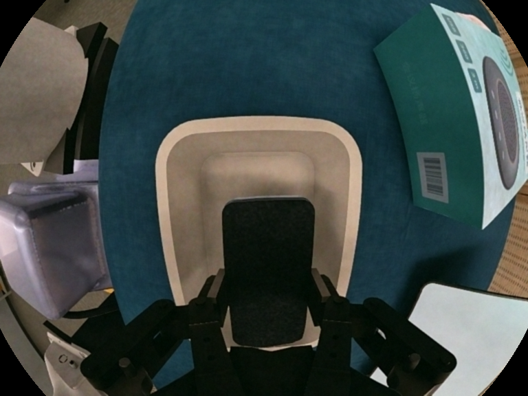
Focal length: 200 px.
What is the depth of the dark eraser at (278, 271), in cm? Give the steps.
True size ≈ 5.3 cm
Edge pixels: (224, 271), (311, 271)
Size in pixels = 311 − 224 = 87 px
Depth = focal length × true size / size in pixels = 200 × 5.3 / 87 = 12.2 cm
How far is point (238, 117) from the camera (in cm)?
10.6
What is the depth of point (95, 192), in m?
0.30
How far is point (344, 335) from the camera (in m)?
0.06
